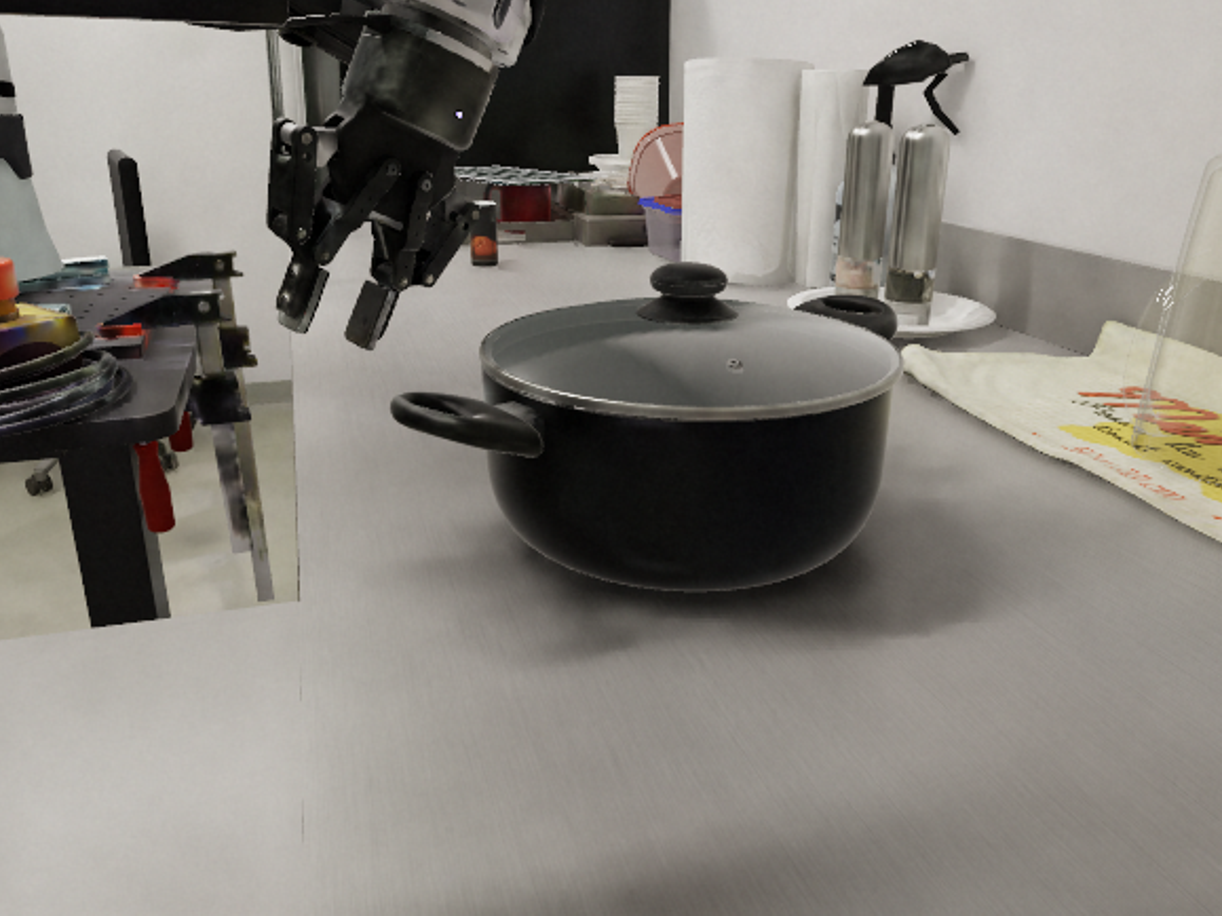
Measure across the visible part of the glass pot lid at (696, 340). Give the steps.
Actual size ≈ 24.1 cm
Endpoints: (481, 340), (888, 340)
Apparent size = 888 − 481 = 407 px
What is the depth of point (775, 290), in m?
1.297
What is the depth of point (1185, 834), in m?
0.357
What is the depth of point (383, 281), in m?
0.560
